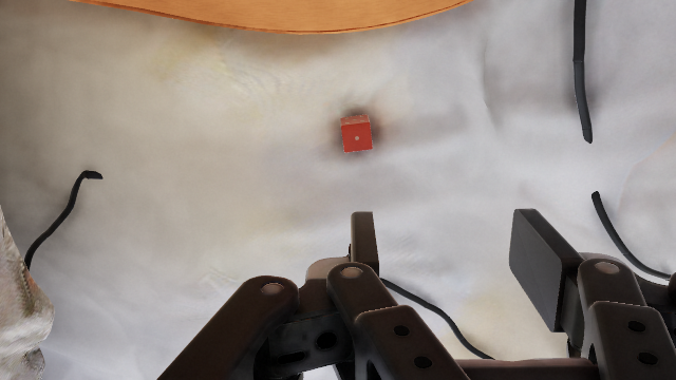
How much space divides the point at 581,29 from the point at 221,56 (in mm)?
166

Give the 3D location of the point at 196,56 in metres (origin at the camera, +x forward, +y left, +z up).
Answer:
(0.249, 0.069, 0.065)

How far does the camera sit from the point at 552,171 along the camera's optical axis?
0.973ft

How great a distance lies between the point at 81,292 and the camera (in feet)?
1.173

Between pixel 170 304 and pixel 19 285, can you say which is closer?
pixel 19 285

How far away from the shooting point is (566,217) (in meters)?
0.320

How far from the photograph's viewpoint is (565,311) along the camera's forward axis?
0.427ft

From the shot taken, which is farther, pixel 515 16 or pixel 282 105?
pixel 282 105

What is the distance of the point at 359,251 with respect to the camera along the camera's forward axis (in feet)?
0.448

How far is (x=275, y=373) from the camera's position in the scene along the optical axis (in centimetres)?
11.7

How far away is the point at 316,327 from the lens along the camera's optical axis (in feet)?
0.382

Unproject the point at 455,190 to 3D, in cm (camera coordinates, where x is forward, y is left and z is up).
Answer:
(30.4, -7.0, 0.0)

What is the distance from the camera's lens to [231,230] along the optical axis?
12.40 inches

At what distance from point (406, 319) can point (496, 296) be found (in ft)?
0.941

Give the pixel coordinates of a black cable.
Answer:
[579,22]

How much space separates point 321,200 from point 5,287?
0.167m

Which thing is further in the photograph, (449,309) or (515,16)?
(449,309)

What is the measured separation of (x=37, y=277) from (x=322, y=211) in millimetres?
207
